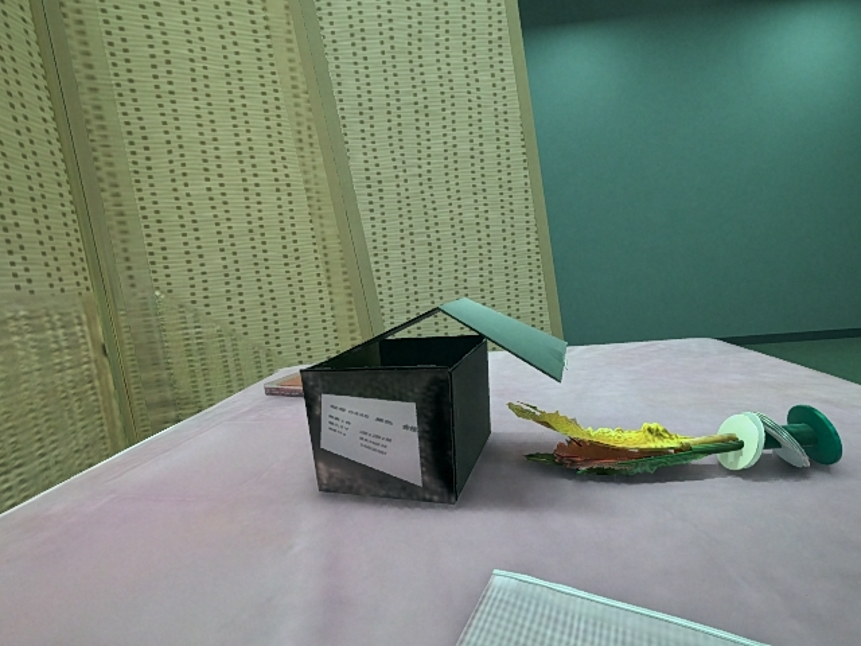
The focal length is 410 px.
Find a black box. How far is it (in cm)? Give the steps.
Location: (406, 421)
Opposite edges: (314, 465), (566, 350)
Apparent size = √((566 − 314)² + (465 − 350)²) = 277 px
Real size ≈ 18.5 cm
Distance = focal length × real size / apparent size = 410 × 18.5 / 277 = 27.4 cm
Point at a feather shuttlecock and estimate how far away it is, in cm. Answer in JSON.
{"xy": [756, 429], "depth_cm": 25.5}
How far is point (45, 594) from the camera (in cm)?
20.8
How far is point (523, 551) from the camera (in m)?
0.21
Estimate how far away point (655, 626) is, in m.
0.15
